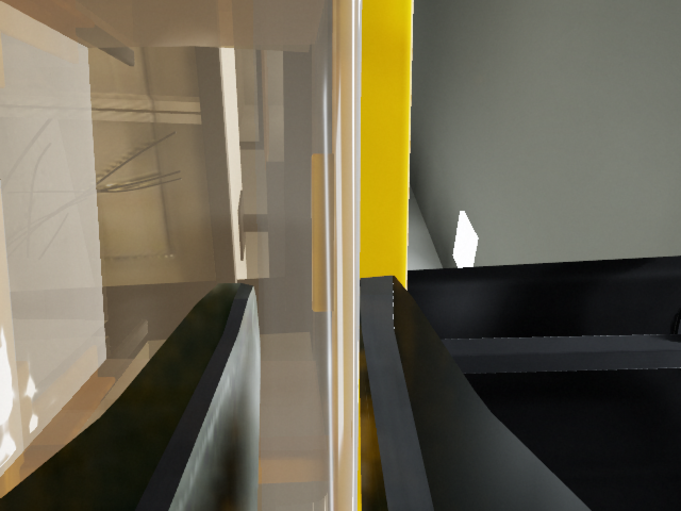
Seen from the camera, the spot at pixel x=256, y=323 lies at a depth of 3.0 in.
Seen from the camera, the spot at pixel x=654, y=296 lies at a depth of 63.0 in.
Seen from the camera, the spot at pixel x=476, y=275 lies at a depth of 57.8 in.
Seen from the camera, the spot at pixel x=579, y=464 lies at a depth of 55.0 in.
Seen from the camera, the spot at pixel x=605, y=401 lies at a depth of 61.1 in.
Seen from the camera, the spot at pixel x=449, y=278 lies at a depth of 57.9 in.
